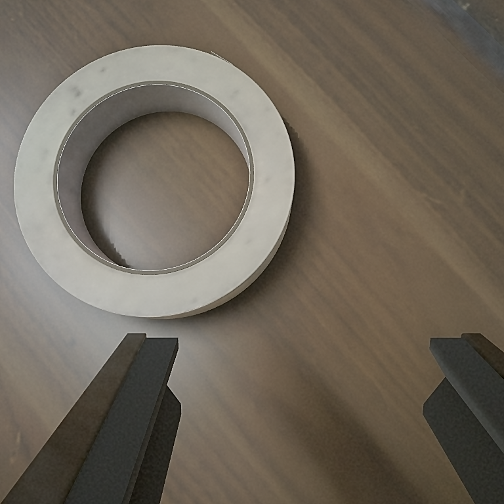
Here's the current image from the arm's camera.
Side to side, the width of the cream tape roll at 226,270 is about 11.3cm.
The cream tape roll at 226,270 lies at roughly 18.8cm from the camera.
